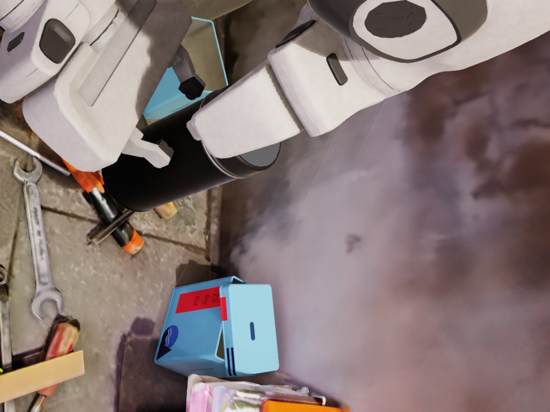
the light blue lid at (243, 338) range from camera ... 30 inches
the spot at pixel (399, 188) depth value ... 29 inches
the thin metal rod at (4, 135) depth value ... 28 inches
